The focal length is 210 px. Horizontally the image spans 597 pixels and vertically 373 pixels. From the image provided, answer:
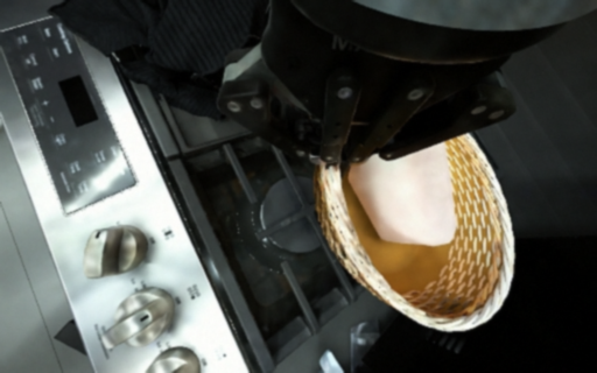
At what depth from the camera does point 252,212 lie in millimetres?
296

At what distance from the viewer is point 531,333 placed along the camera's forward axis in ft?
0.73

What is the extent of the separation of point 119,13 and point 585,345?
59.3 centimetres

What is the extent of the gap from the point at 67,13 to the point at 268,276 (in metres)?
0.40

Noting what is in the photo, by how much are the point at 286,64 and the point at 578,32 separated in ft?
1.66

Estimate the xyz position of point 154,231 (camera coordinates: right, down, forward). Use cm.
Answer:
(-16.2, 5.1, 23.1)

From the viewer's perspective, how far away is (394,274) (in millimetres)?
217

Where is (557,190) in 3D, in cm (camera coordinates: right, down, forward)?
(47.3, 0.7, 37.4)

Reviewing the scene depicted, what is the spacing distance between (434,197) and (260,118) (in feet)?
0.51

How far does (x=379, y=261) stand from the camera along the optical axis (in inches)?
8.80

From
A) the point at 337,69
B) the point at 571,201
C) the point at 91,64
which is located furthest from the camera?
the point at 571,201

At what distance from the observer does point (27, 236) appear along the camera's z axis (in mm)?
863

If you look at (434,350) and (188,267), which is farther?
(434,350)

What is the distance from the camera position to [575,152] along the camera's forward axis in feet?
1.12

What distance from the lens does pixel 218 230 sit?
0.28 m

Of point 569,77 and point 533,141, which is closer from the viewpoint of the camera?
point 569,77

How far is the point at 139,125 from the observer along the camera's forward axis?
24.9 cm
